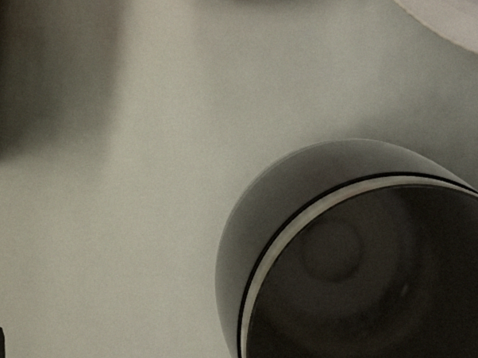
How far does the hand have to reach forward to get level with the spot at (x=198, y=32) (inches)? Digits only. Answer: 5.7
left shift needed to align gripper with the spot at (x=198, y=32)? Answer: yep
